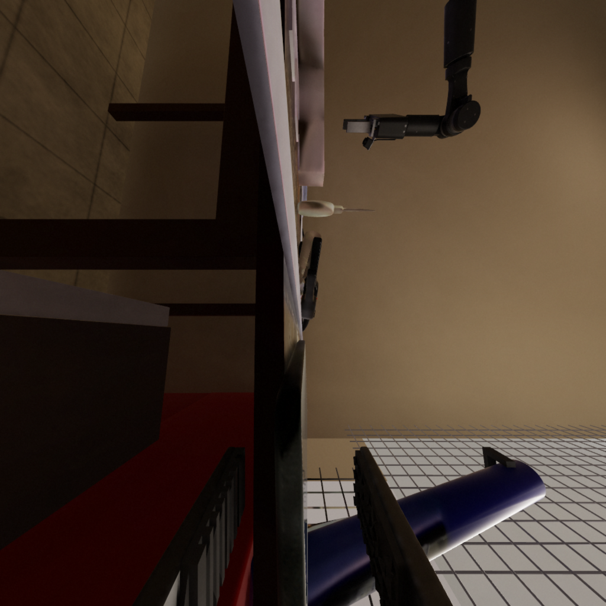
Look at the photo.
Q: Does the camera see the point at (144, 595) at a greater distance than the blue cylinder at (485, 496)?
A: Nope.
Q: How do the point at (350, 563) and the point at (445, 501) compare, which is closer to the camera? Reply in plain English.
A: The point at (350, 563) is closer.
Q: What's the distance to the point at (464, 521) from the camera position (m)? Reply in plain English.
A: Approximately 0.342 metres.
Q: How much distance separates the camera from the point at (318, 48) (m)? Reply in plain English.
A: Roughly 0.348 metres.
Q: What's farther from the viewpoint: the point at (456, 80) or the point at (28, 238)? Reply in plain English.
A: The point at (456, 80) is more distant.
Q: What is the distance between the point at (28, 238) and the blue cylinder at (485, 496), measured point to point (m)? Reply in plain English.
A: Somewhere around 0.814 metres.
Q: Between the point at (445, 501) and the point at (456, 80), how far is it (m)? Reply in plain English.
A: Approximately 0.924 metres.
